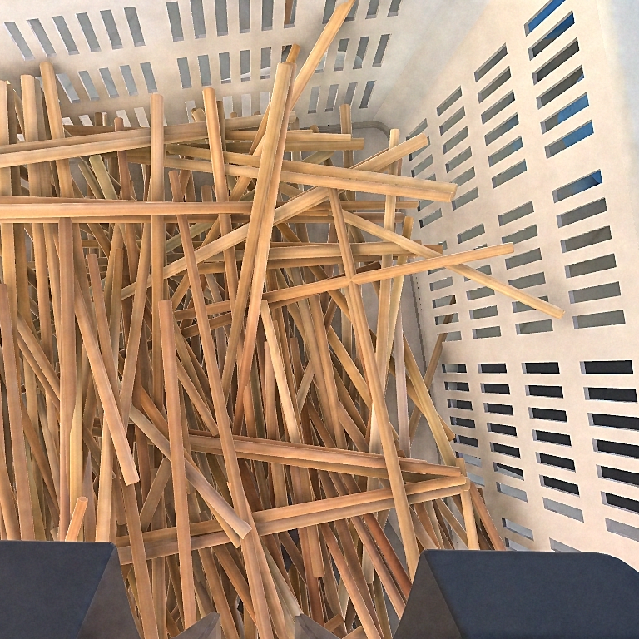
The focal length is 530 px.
Relative to the camera, the surface at 556,45 sits at a depth of 23 cm.
To bring the tool in line with the surface at 556,45, nudge it right.
Distance from the fingertips to the surface at 371,374: 15 cm.
Aiming the end effector at the surface at 556,45 requires, in the camera image, a move up.
